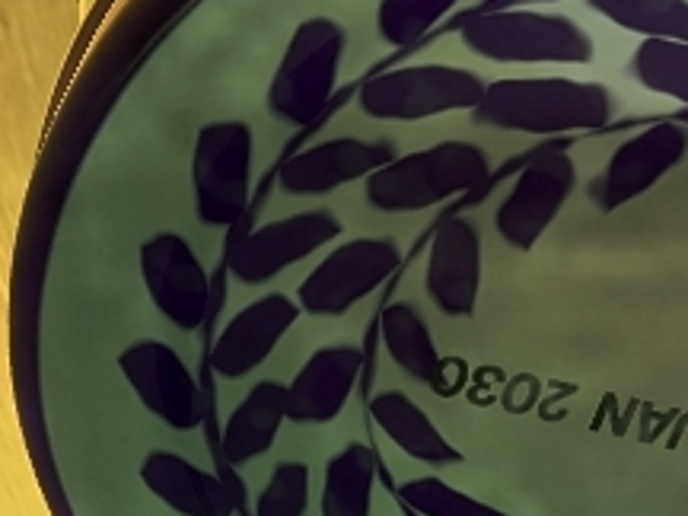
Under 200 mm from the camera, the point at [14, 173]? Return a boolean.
false
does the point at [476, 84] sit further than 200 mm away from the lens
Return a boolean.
false
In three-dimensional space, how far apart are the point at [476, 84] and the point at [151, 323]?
19 mm
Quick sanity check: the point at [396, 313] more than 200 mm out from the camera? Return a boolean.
false
